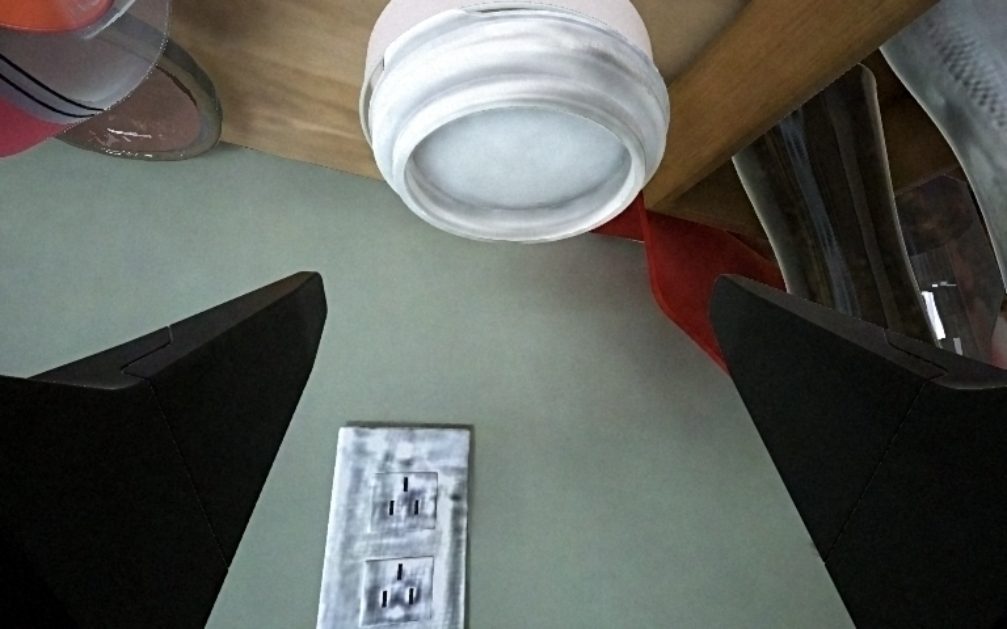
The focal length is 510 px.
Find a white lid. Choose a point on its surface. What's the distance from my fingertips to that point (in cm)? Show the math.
Where the fingertips would meet: pixel (519, 295), depth ≈ 11.4 cm
White lid: pixel (580, 129), depth ≈ 15.4 cm
Forward = object depth − fingertip depth = 15.4 − 11.4 = 4.0 cm
Right of the fingertips ≈ 1.9 cm
Down from the fingertips ≈ -5.2 cm
Total distance = √(forward² + right² + down²) = √(4.0² + 1.9² + (-5.2)²) = 6.8 cm
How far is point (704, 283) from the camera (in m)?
0.252
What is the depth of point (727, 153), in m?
0.201
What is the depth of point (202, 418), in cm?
7.2
